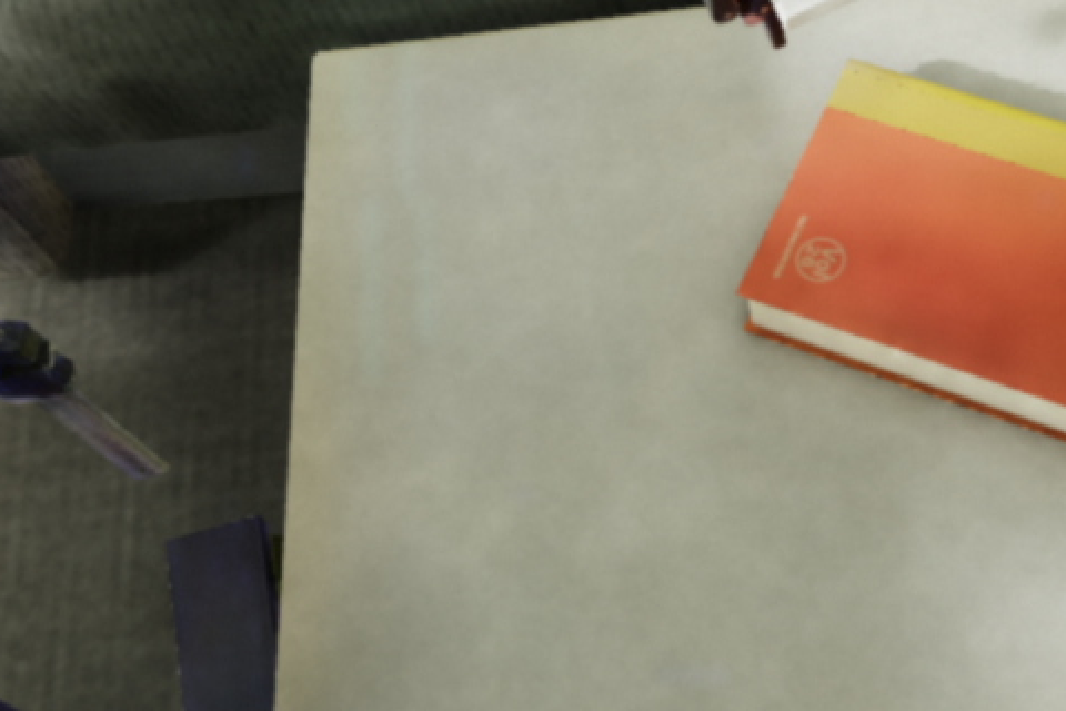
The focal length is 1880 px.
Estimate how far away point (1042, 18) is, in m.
1.098
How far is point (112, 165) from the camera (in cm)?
150.0
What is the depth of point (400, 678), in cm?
95.5
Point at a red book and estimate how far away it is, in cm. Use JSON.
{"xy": [944, 214], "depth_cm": 99.7}
